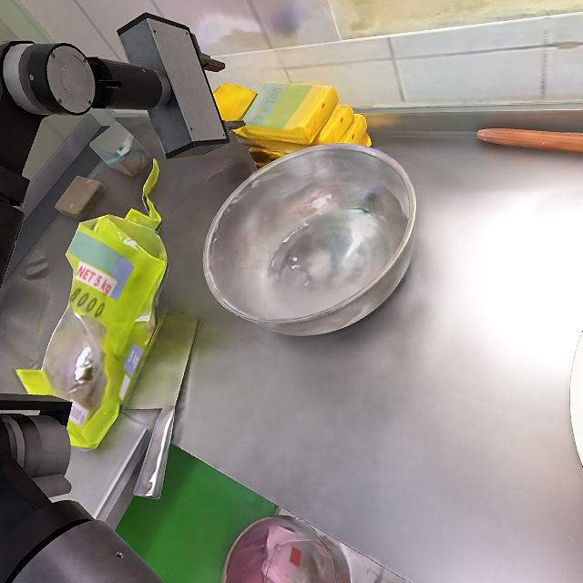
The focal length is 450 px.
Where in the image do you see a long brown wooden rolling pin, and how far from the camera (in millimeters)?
(506, 138), 628 millimeters

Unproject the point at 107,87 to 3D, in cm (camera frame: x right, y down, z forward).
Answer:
(-16.8, -18.5, 40.6)

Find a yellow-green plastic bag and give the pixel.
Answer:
(88, 336)

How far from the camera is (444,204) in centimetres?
63.5

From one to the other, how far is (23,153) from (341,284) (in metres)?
0.405

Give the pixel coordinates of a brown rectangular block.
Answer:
[80, 189]

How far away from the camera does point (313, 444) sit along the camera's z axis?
0.529m

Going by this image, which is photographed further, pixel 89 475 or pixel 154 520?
pixel 154 520

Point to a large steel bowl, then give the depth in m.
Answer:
[328,214], 0.711 m

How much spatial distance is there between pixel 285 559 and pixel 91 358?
70.1cm

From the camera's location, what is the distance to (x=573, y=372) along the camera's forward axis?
458 mm

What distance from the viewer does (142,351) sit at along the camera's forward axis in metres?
0.693

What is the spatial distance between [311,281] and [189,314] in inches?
8.30

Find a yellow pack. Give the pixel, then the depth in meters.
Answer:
(272, 113), 0.689 meters

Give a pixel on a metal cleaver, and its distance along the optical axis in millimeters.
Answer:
(164, 351), 698 millimeters

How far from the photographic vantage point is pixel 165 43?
0.485 m

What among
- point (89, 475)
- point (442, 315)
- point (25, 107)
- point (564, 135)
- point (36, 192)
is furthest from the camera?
point (36, 192)

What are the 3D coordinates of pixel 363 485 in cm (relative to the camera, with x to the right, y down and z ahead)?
(7.8, 21.0, 48.4)

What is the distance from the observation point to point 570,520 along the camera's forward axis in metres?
0.400

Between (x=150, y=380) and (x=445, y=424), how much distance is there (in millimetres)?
428

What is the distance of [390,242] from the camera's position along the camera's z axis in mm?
634

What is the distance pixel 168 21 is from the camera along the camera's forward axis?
1.643 feet

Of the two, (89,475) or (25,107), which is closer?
(25,107)
